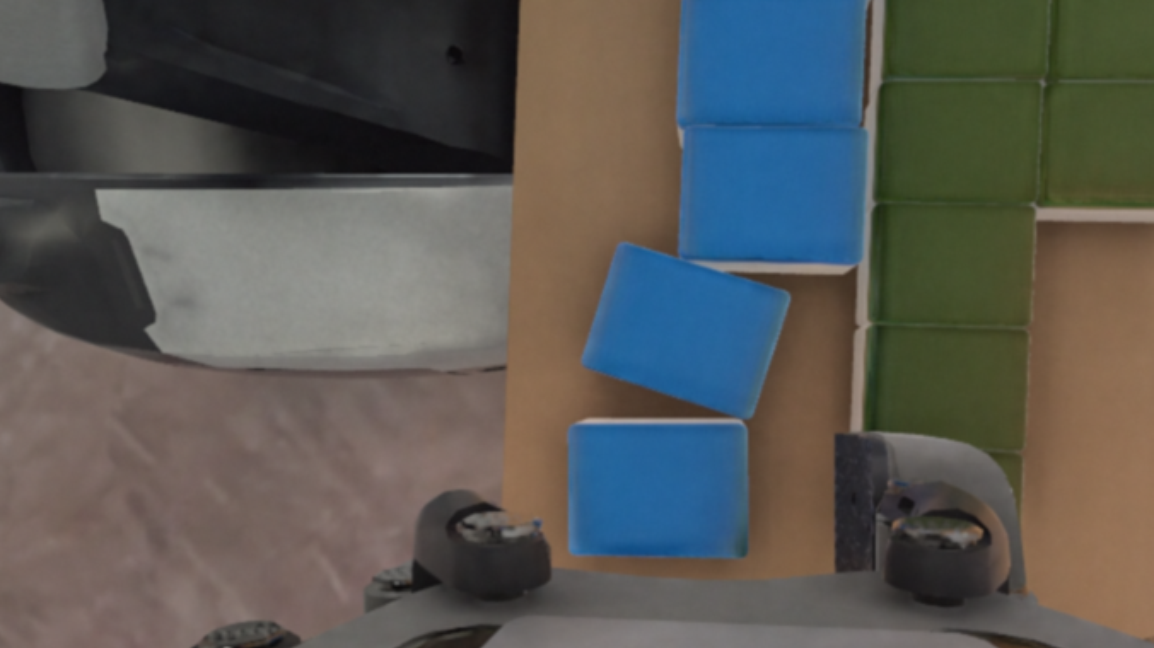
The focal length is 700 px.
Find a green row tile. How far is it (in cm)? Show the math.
Position in the image: (1137, 166)
Endpoints: (1123, 82), (1123, 221)
Size in pixels = 221 - 82 = 139 px
Real size ≈ 3.2 cm
Depth = focal length · real size / size in pixels = 700 · 3.2 / 139 = 16.1 cm
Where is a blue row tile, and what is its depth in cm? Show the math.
Position in the image: (659, 483)
Endpoints: (568, 487), (747, 489)
Size in pixels = √((747 - 568)² + (489 - 487)²) = 179 px
Real size ≈ 4.2 cm
Depth = focal length · real size / size in pixels = 700 · 4.2 / 179 = 16.4 cm
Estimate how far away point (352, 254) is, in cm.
58.3
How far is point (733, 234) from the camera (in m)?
0.16
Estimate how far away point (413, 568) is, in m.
0.08
